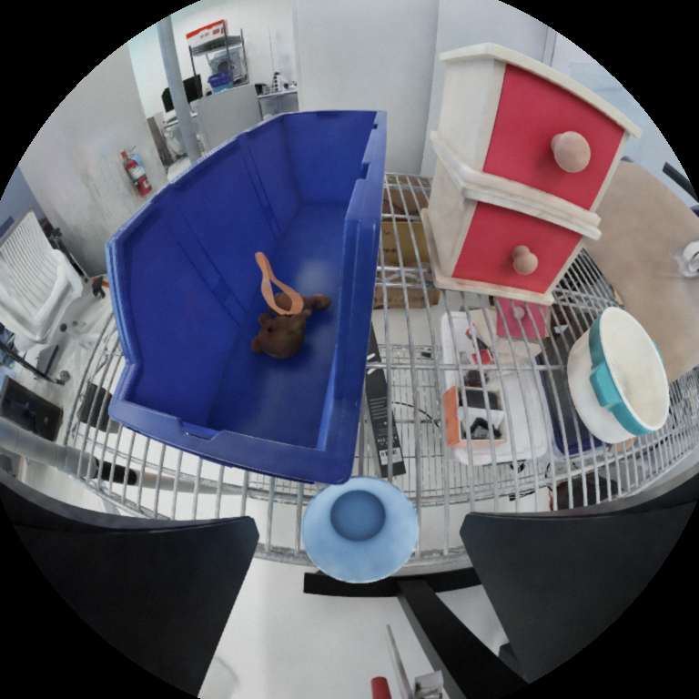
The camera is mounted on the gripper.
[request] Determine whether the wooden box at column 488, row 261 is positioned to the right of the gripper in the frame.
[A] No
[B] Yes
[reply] B
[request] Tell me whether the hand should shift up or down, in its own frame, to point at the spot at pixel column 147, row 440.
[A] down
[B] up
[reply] A
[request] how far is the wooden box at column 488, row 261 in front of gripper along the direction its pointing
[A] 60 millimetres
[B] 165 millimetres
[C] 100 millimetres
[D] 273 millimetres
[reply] B
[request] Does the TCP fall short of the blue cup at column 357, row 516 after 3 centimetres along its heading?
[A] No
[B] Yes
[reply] B
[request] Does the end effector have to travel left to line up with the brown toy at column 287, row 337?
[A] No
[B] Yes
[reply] B
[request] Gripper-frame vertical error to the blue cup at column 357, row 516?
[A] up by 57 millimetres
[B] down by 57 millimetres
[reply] B
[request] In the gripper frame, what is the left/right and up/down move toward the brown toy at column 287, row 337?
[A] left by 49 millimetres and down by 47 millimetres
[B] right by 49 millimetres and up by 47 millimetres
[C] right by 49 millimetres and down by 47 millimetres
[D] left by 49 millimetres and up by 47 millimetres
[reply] D
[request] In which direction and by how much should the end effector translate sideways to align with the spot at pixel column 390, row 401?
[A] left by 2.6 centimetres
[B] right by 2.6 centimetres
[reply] B
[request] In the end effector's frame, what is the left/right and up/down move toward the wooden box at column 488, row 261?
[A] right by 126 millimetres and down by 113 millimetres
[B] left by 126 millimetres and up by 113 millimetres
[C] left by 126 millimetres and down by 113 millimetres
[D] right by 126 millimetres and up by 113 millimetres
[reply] D
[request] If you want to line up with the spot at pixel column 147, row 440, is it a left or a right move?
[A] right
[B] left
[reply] B
